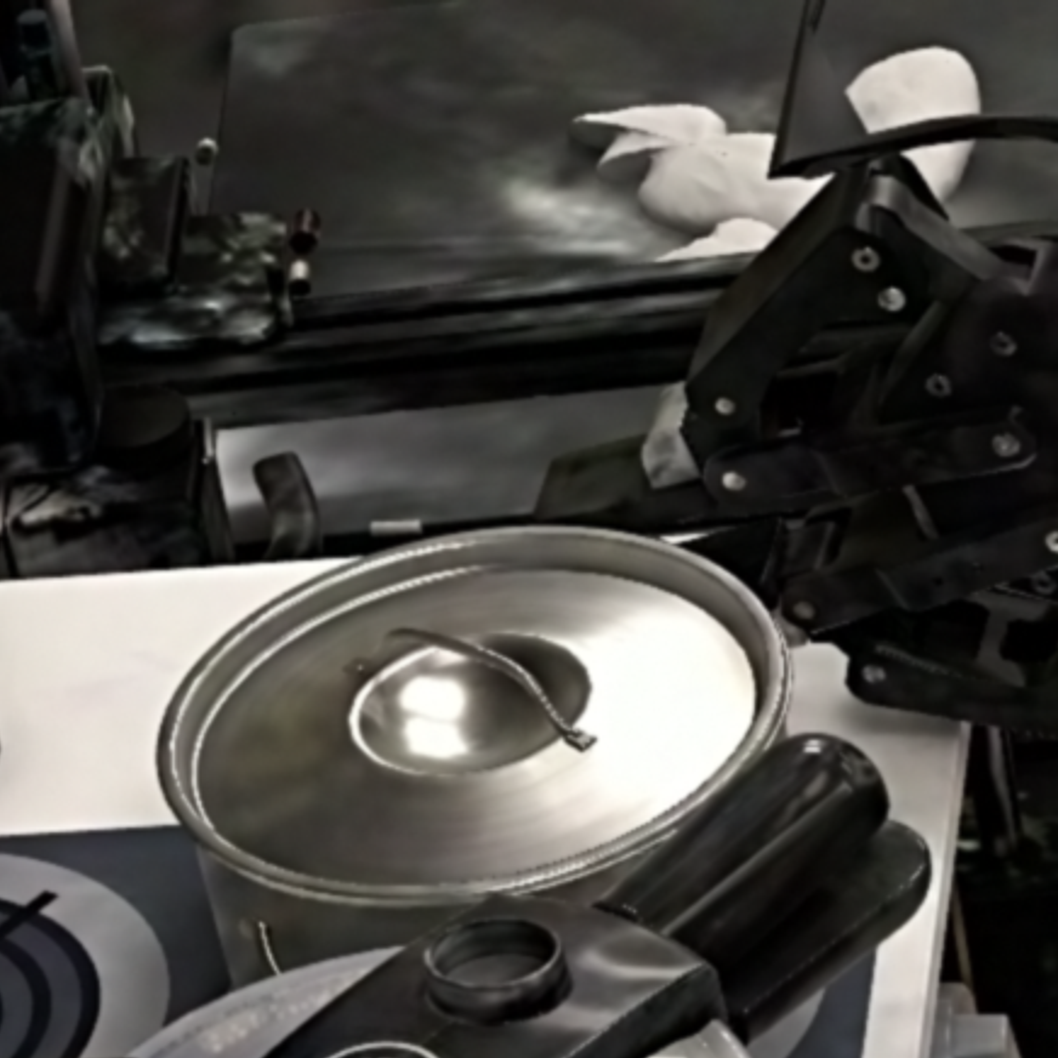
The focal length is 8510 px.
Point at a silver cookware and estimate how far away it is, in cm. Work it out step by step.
Pixel: (425, 683)
Edge pixels: (158, 775), (784, 650)
Apparent size = √((784 − 158)² + (775 − 650)²) = 638 px
True size ≈ 12.0 cm
Depth = focal length × true size / apparent size = 8510 × 12.0 / 638 = 160.1 cm
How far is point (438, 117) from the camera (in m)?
2.071
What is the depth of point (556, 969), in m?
1.441
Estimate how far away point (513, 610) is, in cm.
163.2
